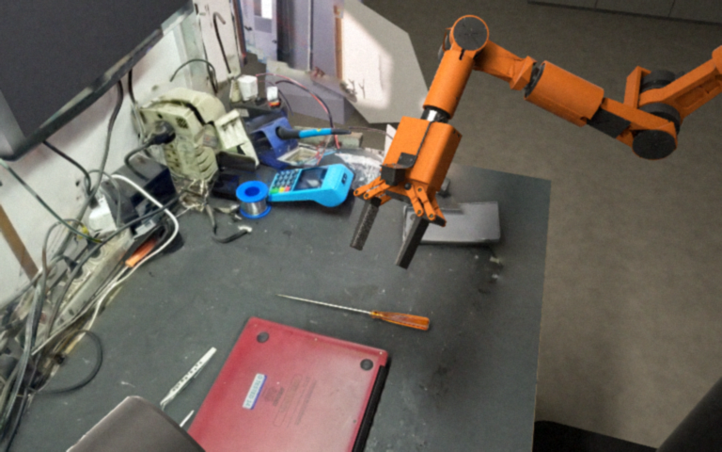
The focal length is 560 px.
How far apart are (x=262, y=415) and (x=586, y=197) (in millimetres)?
1791

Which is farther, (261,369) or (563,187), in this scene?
(563,187)

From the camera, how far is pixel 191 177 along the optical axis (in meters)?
1.112

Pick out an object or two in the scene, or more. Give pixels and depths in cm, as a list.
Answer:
- blue card payment terminal [334,190]: 101.2 cm
- blue solder wire spool [255,209]: 104.3 cm
- blue soldering iron stand [272,150]: 114.1 cm
- off-white plastic casing [236,127]: 110.9 cm

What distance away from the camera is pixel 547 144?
2429 mm

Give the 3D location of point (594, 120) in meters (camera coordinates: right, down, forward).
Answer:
(0.331, -0.150, 0.801)

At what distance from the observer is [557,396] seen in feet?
5.243

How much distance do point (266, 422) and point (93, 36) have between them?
0.591 metres

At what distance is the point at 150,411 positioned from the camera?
0.160 metres

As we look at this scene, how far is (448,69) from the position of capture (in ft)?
2.437

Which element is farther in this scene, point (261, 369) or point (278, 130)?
point (278, 130)

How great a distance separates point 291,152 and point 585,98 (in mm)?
581

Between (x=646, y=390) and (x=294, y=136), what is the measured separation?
1.250m

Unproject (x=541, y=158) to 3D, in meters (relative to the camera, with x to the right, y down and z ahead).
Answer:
(0.757, -0.281, 2.360)

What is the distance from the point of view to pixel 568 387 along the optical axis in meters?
1.619

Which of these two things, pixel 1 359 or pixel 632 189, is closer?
pixel 1 359

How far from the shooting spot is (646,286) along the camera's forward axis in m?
1.880

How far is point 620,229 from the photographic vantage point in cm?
206.9
